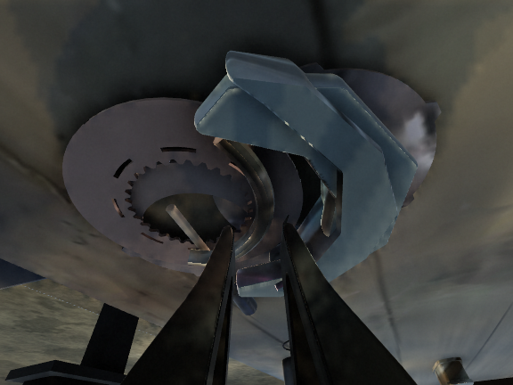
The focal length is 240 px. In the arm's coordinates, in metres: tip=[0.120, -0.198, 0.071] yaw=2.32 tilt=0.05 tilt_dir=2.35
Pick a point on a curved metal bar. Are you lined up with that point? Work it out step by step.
Curved metal bar: pixel (264, 220)
Where the gripper would land: (256, 219)
Error right in the picture ~ 0.003 m
Error up in the picture ~ 0.002 m
Picture right, in the arm's axes = (cos(yaw), sin(yaw)) = (cos(2.32), sin(2.32)) = (-0.681, 0.732)
Picture up, in the arm's axes = (-sin(yaw), cos(yaw)) = (-0.732, -0.681)
Move = error right * picture right + error up * picture up = 0.003 * (-0.681, 0.732) + 0.002 * (-0.732, -0.681) = (-0.004, 0.001) m
New position = tip + move = (0.120, -0.198) + (-0.004, 0.001) = (0.116, -0.197) m
Length of the move = sqrt((-0.004)**2 + 0.001**2) = 0.004 m
Lined up (within 0.02 m)? 0.004 < 0.02, so yes
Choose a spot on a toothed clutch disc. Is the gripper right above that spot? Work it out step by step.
Toothed clutch disc: pixel (156, 124)
Where the gripper would land: (256, 219)
Error right in the picture ~ -0.036 m
Error up in the picture ~ 0.044 m
Picture right, in the arm's axes = (cos(yaw), sin(yaw)) = (cos(2.32), sin(2.32)) = (-0.681, 0.732)
Picture up, in the arm's axes = (-sin(yaw), cos(yaw)) = (-0.732, -0.681)
Move = error right * picture right + error up * picture up = -0.036 * (-0.681, 0.732) + 0.044 * (-0.732, -0.681) = (-0.008, -0.056) m
New position = tip + move = (0.120, -0.198) + (-0.008, -0.056) = (0.112, -0.254) m
Length of the move = sqrt((-0.008)**2 + (-0.056)**2) = 0.057 m
Lined up (within 0.02 m)? 0.057 >= 0.02, so no
